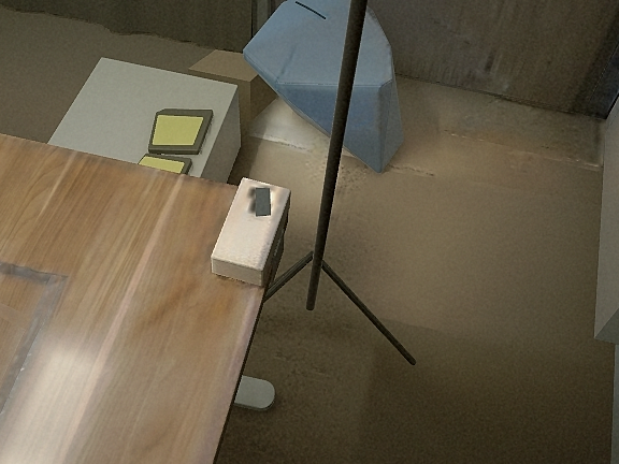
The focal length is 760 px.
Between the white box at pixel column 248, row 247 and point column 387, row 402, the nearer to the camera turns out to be the white box at pixel column 248, row 247.
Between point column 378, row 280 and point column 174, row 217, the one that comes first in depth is point column 174, row 217.
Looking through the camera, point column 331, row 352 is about 6 ft away.
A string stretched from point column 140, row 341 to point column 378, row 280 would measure 4 ft.
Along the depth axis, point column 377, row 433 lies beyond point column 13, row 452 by 3 ft.
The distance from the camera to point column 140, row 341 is 3 ft.
